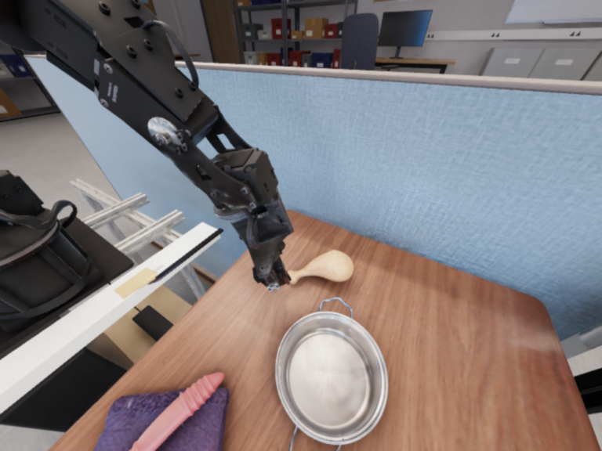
<question>please estimate depth for the silver pot located at (346, 380)
Round it. Reply in plain English.</question>
<answer>The silver pot located at (346, 380) sits about 20 cm away.</answer>
<question>Depth to the red handled spoon located at (173, 413), please. Round it. Reply in plain English.</question>
<answer>16 cm.</answer>
<question>Depth estimate for pixel (278, 329), please. Round it. Reply in plain English.</question>
<answer>Depth: 24 cm.</answer>
<question>Would you say pixel (96, 196) is behind pixel (469, 371), depth-wise, from the camera's view?</question>
<answer>yes</answer>
<question>What's the camera's distance to the chicken leg located at (334, 267)? Round it. Reply in plain English.</question>
<answer>26 cm.</answer>
<question>Is pixel (48, 211) nearer to the point the photo was taken from than pixel (511, 426)?</question>
<answer>no</answer>
<question>Depth reading at pixel (302, 410)? Round it. Reply in plain English.</question>
<answer>That's 18 cm.</answer>
